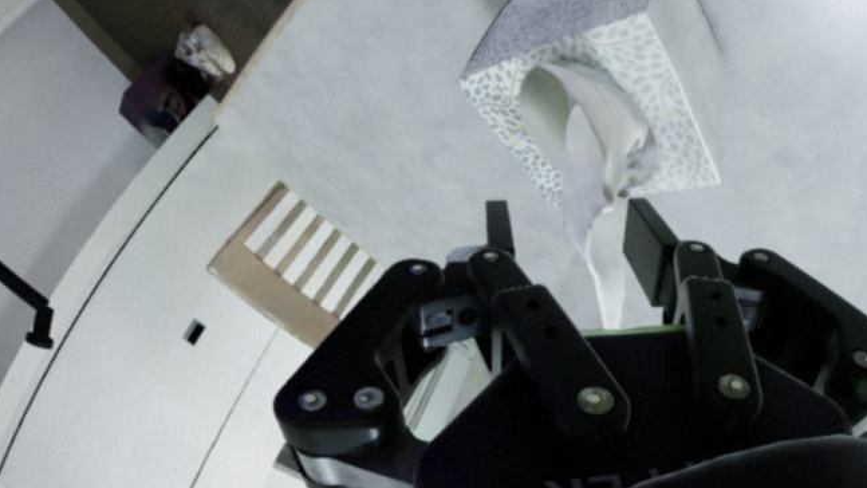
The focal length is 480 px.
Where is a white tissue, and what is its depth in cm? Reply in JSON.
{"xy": [587, 177], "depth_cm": 16.4}
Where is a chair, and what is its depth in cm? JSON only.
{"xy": [265, 290], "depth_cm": 104.8}
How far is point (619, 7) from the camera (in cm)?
19.1
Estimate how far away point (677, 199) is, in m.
0.429
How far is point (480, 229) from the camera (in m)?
0.621
